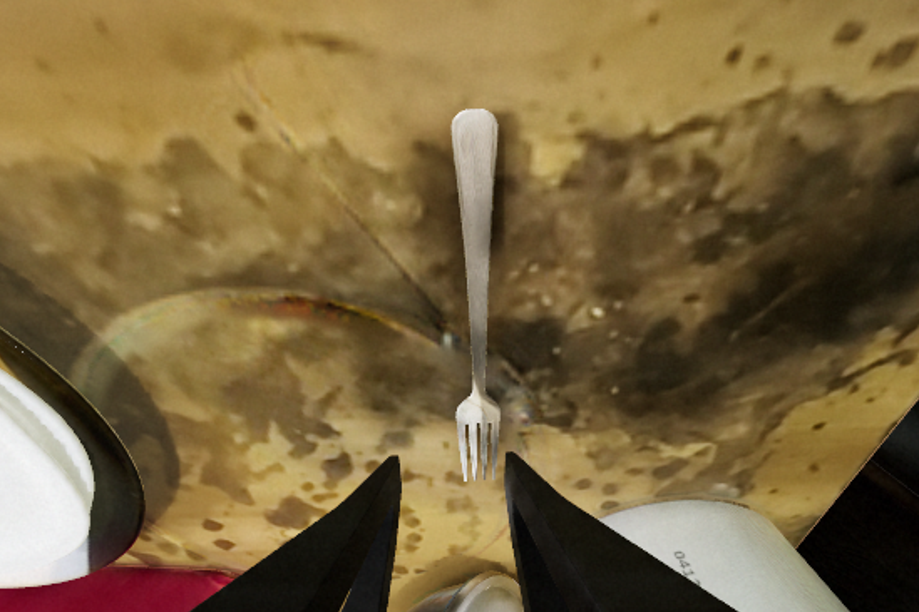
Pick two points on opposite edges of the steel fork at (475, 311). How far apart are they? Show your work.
Actual span ~ 14.9 cm
Edges: (474, 110), (477, 422)
Span in the image = sqrt((477 - 474)**2 + (422 - 110)**2) = 312 px
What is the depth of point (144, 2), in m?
0.11
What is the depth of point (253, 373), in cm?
17.8
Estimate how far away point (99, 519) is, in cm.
20.0
